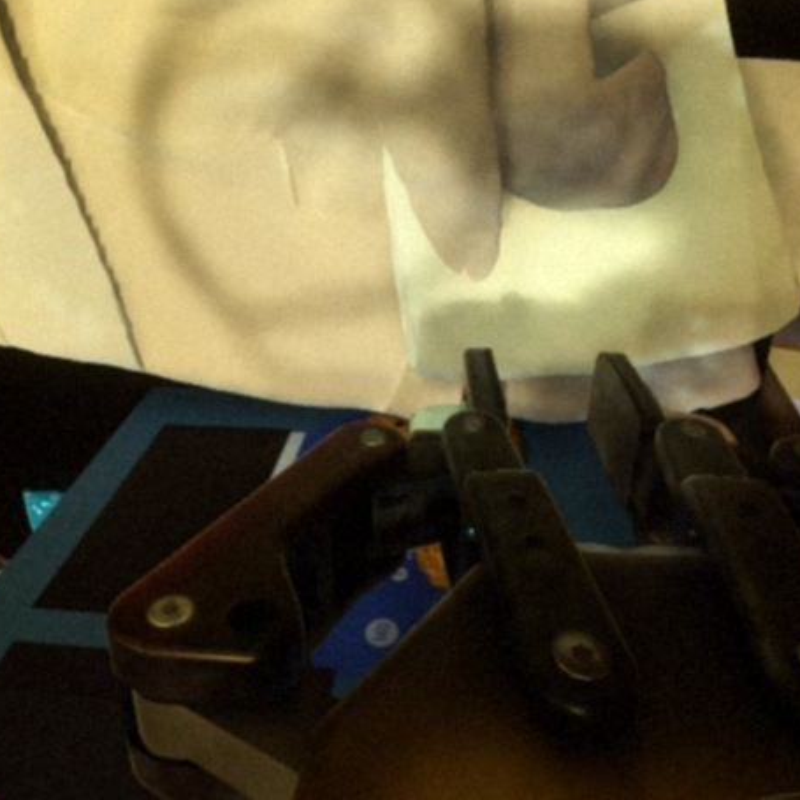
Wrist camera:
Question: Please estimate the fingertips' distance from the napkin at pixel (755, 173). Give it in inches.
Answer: 3.8 inches

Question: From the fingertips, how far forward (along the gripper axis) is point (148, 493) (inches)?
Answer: 1.8 inches

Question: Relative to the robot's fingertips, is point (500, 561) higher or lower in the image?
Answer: Lower

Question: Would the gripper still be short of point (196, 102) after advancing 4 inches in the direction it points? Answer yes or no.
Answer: No

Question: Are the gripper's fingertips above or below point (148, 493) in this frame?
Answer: Above

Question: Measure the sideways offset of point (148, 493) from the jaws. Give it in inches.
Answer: 4.9 inches left

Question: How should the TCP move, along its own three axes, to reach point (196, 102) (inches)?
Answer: 4.0 inches left, 2.4 inches up, 2.7 inches forward

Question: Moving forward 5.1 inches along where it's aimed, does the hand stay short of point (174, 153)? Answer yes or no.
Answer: No

